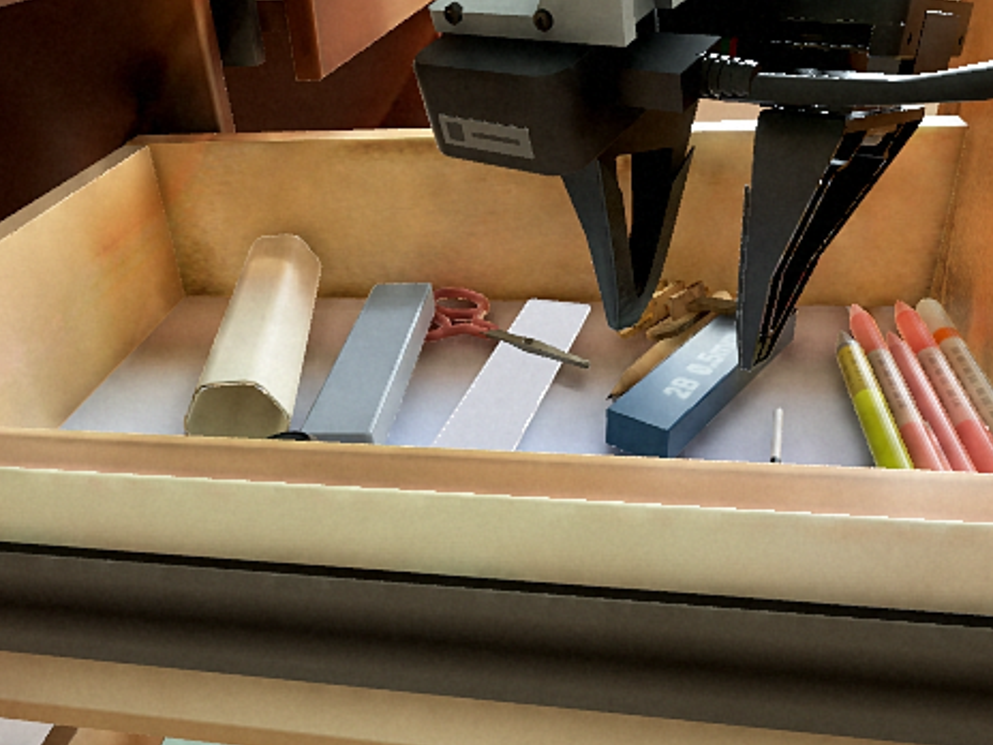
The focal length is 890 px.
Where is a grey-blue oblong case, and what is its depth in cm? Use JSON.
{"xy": [392, 324], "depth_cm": 34.7}
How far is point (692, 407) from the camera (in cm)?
28.9
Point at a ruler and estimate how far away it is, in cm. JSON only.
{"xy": [523, 386], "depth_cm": 33.1}
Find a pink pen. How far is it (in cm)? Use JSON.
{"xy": [899, 403], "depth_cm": 29.2}
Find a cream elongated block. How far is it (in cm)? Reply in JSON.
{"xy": [236, 390], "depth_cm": 33.9}
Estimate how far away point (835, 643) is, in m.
0.162
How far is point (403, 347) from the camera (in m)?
0.331
